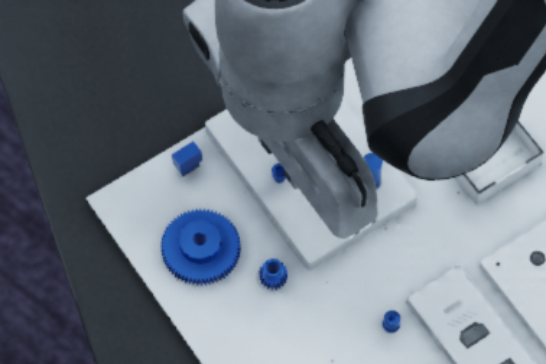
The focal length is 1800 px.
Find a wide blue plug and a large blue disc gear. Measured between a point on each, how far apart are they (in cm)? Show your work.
Wide blue plug: pixel (185, 162), depth ≈ 142.5 cm
Large blue disc gear: pixel (175, 237), depth ≈ 141.6 cm
Offset across the image ≈ 6.0 cm
Depth offset = 142.5 - 141.6 = 0.9 cm
Distance = sqrt(offset across the image^2 + depth offset^2) = sqrt(6.0^2 + 0.9^2) = 6.1 cm
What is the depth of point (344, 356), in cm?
139.3
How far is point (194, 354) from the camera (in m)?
1.40
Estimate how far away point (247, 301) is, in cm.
140.8
